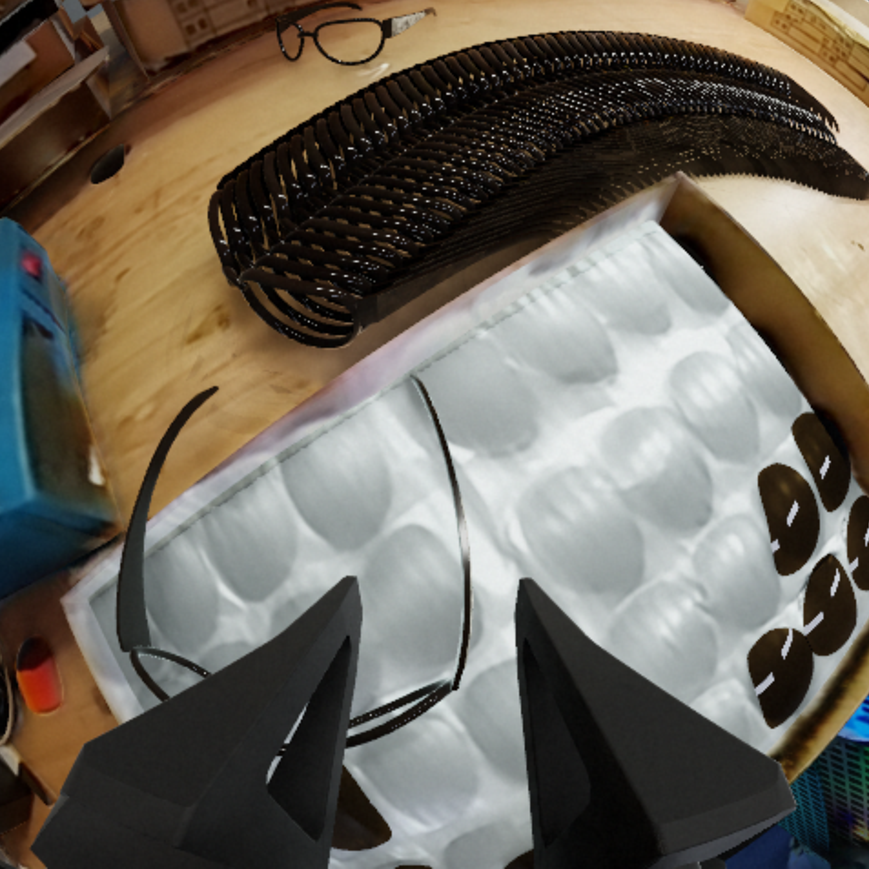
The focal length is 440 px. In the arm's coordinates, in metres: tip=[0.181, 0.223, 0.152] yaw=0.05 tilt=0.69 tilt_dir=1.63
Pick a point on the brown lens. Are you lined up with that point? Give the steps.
Brown lens: pixel (826, 618)
Going straight down, the gripper lands at: (443, 578)
Error right in the image ≈ 0.204 m
Error up in the image ≈ -0.041 m
Image right, in the arm's axes = (cos(yaw), sin(yaw)) = (cos(0.05), sin(0.05)) = (0.999, 0.050)
Image up, in the arm's axes = (-sin(yaw), cos(yaw)) = (-0.050, 0.999)
Move = error right × image right + error up × image up = 0.204 × (0.999, 0.050) + (-0.041) × (-0.050, 0.999) = (0.206, -0.031) m
New position = tip + move = (0.181, 0.223) + (0.206, -0.031) = (0.387, 0.192) m
Distance to move = √(0.206² + (-0.031)²) = 0.208 m
Lined up (within 0.02 m)? 0.208 ≥ 0.02, so no
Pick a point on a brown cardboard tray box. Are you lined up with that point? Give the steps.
Brown cardboard tray box: pixel (806, 345)
Going straight down, the gripper lands at: (443, 578)
Error right in the image ≈ 0.208 m
Error up in the image ≈ 0.112 m
Image right, in the arm's axes = (cos(yaw), sin(yaw)) = (cos(0.05), sin(0.05)) = (0.999, 0.050)
Image up, in the arm's axes = (-sin(yaw), cos(yaw)) = (-0.050, 0.999)
Move = error right × image right + error up × image up = 0.208 × (0.999, 0.050) + 0.112 × (-0.050, 0.999) = (0.202, 0.122) m
New position = tip + move = (0.181, 0.223) + (0.202, 0.122) = (0.383, 0.345) m
Distance to move = √(0.202² + 0.122²) = 0.236 m
Lined up (within 0.02 m)? 0.236 ≥ 0.02, so no
